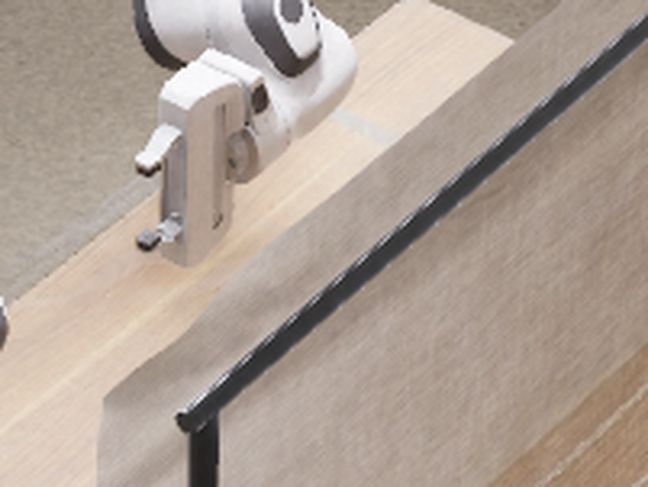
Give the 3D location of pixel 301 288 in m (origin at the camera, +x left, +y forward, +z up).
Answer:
(0.016, 3.179, -0.032)

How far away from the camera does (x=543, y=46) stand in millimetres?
3348

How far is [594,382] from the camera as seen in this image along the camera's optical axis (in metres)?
3.690

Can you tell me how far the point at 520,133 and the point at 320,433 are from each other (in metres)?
0.264

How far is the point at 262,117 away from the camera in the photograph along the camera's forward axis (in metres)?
4.144

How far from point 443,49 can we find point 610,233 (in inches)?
43.23

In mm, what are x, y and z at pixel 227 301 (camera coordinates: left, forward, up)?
(67, 3100, -40)

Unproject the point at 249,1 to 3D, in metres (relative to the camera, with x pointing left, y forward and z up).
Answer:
(0.068, 4.150, 0.223)

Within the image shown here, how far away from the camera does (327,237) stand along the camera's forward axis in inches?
125.31

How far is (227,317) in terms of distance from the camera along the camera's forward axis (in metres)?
3.108

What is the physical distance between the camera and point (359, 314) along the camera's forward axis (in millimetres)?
3272

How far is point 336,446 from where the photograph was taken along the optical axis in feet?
10.918

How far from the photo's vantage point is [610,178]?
355.4 cm

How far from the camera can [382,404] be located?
11.037ft

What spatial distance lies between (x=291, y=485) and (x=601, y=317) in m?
0.452
